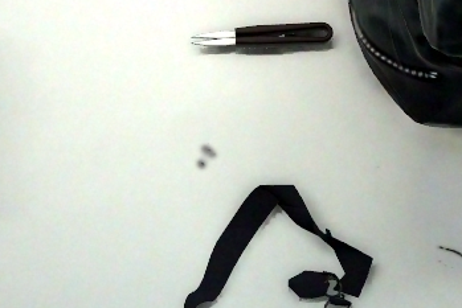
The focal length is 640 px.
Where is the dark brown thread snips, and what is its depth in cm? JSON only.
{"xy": [241, 38], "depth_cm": 47.4}
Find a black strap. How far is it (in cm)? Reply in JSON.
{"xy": [295, 205], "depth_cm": 44.0}
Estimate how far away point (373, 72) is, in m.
0.465
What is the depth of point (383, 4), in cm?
43.4
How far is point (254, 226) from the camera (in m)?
0.443
